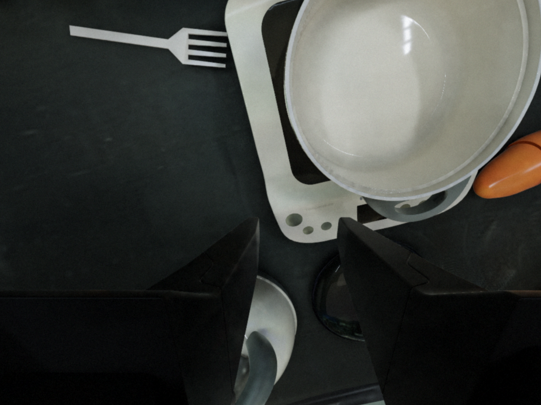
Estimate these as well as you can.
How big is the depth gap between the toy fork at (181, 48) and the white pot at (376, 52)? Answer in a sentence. The camera's distance to the toy fork at (181, 48) is greater than its distance to the white pot at (376, 52) by 29 mm.
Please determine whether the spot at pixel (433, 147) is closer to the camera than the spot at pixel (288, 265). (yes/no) yes
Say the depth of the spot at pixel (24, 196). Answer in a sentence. From the viewpoint of this photo, the spot at pixel (24, 196) is 238 mm away.
